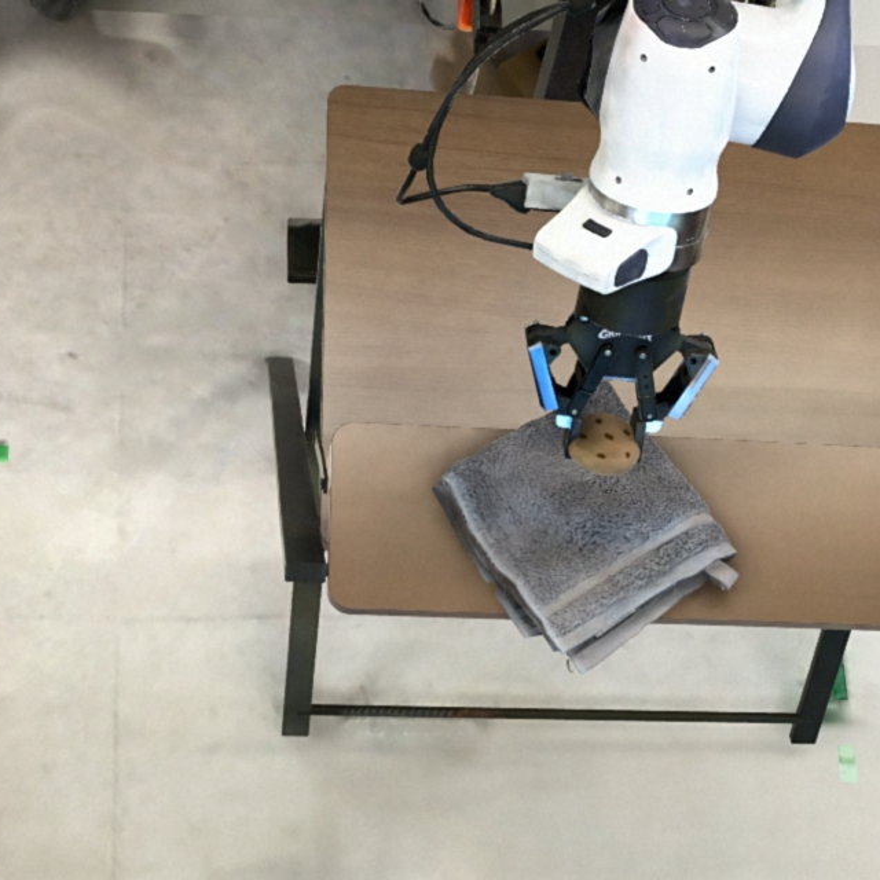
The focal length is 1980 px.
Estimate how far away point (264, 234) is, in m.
2.520
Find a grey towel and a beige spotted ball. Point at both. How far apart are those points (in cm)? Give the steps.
Grey towel: at (575, 567), depth ≈ 149.0 cm
Beige spotted ball: at (601, 431), depth ≈ 144.7 cm
Offset across the image ≈ 10.4 cm
Depth offset = 149.0 − 144.7 = 4.3 cm
Straight-line distance = √(offset across the image² + depth offset²) = √(10.4² + 4.3²) = 11.3 cm
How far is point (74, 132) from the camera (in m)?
2.531
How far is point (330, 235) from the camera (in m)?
1.730
